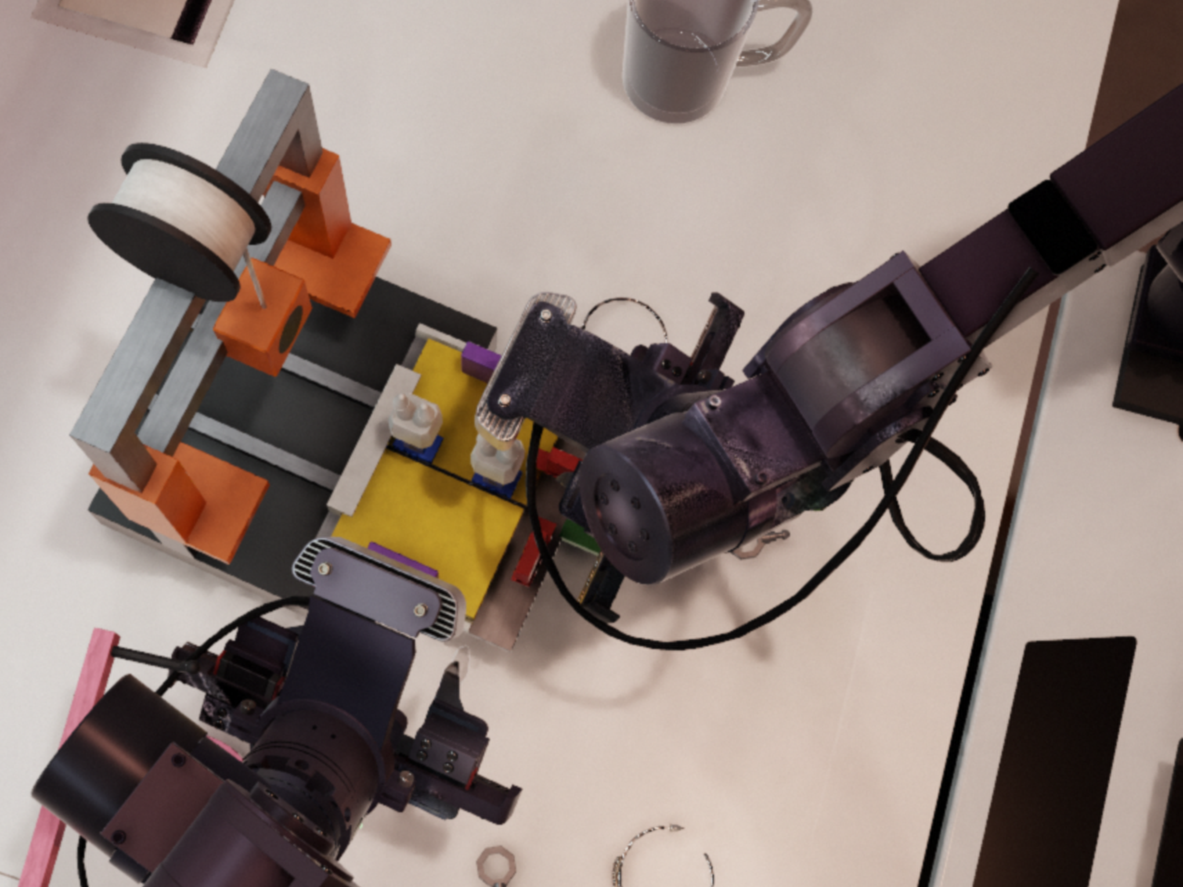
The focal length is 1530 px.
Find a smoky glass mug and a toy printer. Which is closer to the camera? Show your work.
Smoky glass mug: pixel (691, 20), depth ≈ 96.2 cm
Toy printer: pixel (274, 312), depth ≈ 74.1 cm
Depths: 74.1 < 96.2
Answer: toy printer
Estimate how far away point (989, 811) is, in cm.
85.5
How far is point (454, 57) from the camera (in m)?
0.98
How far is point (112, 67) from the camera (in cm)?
97.9
